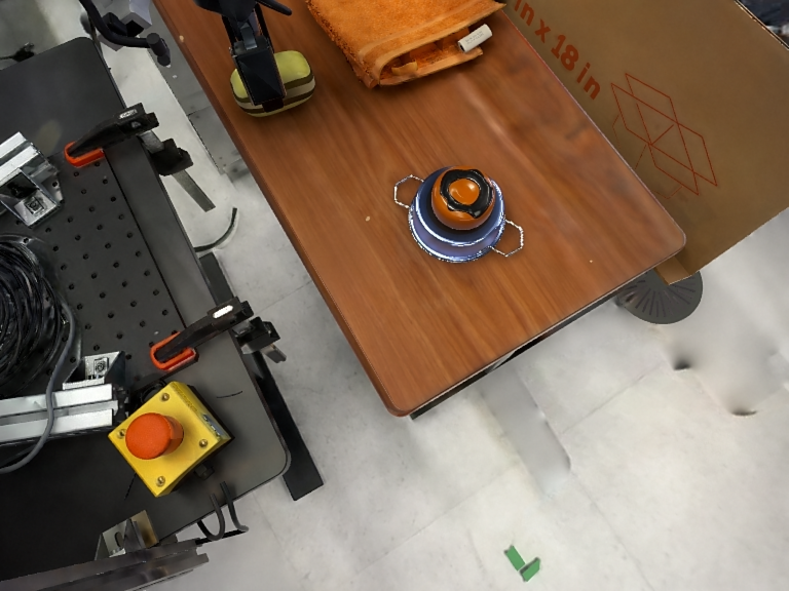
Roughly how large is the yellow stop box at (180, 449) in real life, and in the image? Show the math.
True span ≈ 9.1 cm
Opposite edges: (144, 404), (206, 480)
Span in the image = sqrt((206 - 144)^2 + (480 - 404)^2) = 98 px
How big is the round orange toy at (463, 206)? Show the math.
True span ≈ 6.0 cm
Opposite edges: (463, 166), (463, 229)
Span in the image = 229 - 166 = 63 px
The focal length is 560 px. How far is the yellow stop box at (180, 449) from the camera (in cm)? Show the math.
Distance from the camera = focal length * true span / span in the image = 560 * 9.1 / 98 = 52.0 cm
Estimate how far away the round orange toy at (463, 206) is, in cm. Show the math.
Distance from the camera = focal length * true span / span in the image = 560 * 6.0 / 63 = 53.3 cm
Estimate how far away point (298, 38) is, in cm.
64.8
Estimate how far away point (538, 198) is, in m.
0.582
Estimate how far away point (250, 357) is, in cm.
120.2
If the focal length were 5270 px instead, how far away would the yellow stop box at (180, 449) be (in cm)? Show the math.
Distance from the camera = focal length * true span / span in the image = 5270 * 9.1 / 98 = 489.4 cm
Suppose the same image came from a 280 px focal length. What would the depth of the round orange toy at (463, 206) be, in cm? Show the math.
Distance from the camera = focal length * true span / span in the image = 280 * 6.0 / 63 = 26.7 cm
